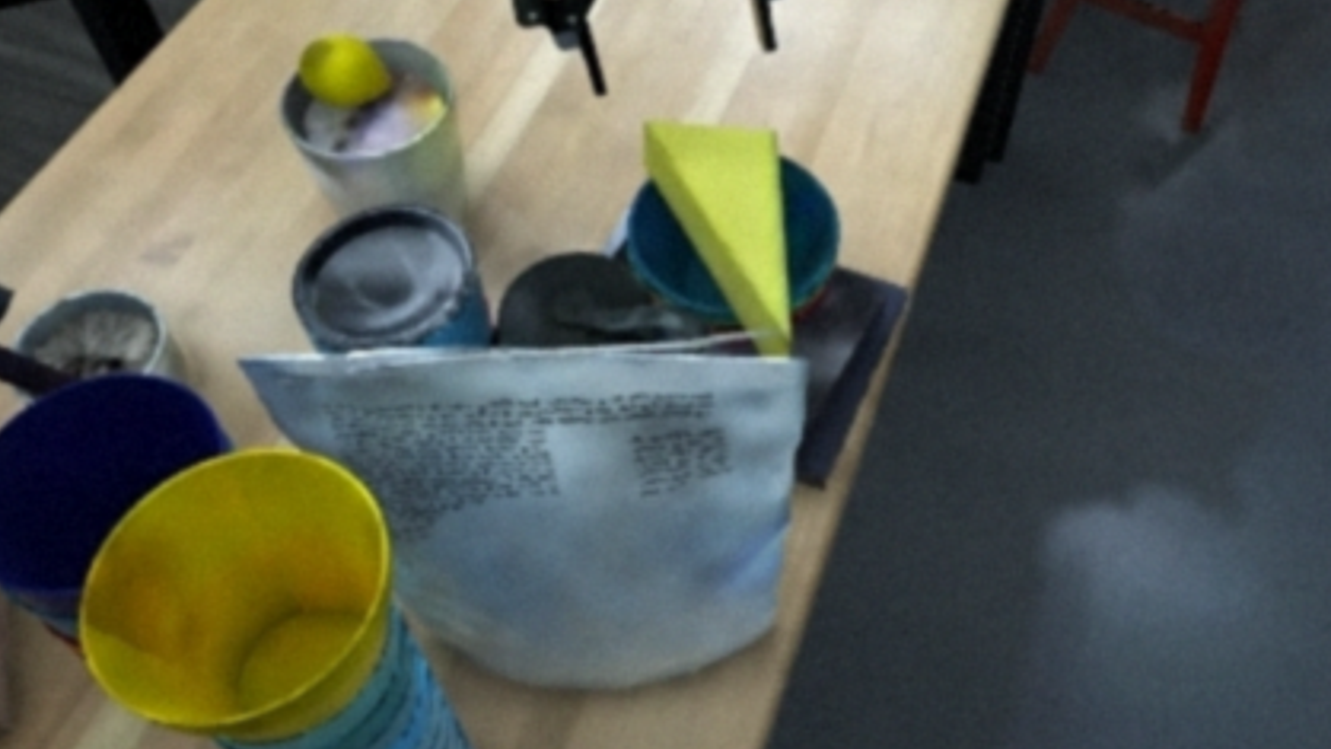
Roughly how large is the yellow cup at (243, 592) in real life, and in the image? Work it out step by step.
Actual size: about 8.9 cm
Endpoints: (89, 576), (388, 608)
Size in the image = sqrt((388 - 89)^2 + (608 - 576)^2) = 301 px
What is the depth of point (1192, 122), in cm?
234.1
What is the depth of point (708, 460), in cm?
53.6
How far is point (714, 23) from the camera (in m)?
0.996
